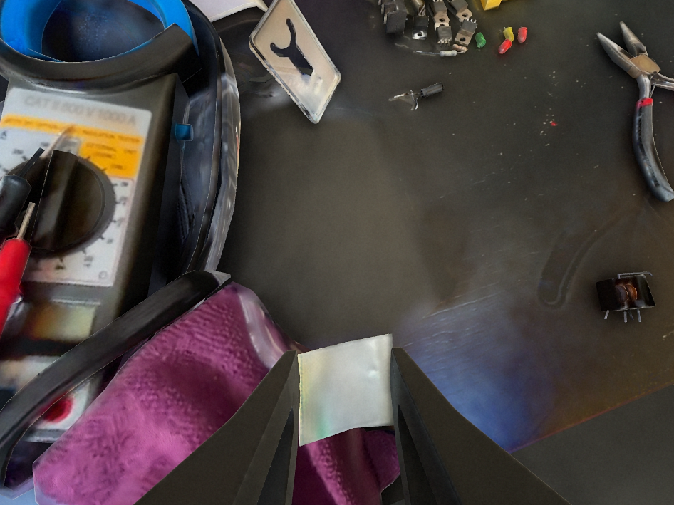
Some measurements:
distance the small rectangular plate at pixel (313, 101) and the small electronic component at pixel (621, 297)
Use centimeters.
I get 20.1 cm.
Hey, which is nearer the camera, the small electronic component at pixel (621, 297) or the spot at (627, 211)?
Should be the small electronic component at pixel (621, 297).
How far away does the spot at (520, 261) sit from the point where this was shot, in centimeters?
About 20.9 cm from the camera.
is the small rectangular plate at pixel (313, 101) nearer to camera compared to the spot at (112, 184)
no
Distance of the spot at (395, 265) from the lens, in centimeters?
21.1 cm, roughly.
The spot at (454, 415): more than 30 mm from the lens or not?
yes
